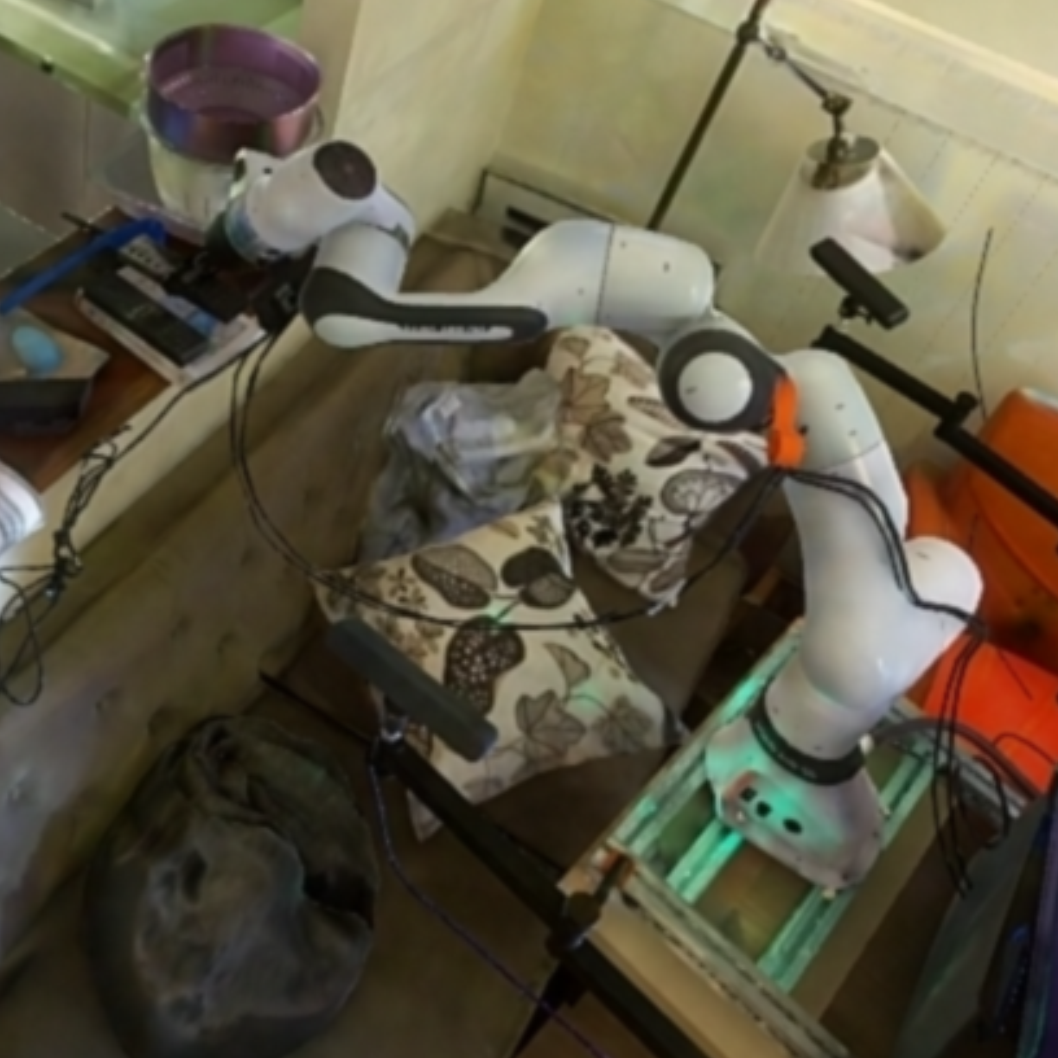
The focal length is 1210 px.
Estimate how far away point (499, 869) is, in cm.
106.5
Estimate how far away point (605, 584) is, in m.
2.160
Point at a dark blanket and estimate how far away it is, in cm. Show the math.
Location: (237, 952)
Edges: (82, 895), (376, 895)
Apparent size = 376 − 82 = 294 px
True size ≈ 38.1 cm
Distance = focal length × true size ÷ apparent size = 1210 × 38.1 ÷ 294 = 156.8 cm
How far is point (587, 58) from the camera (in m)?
2.337
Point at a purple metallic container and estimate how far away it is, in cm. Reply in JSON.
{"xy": [234, 97], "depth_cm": 168.6}
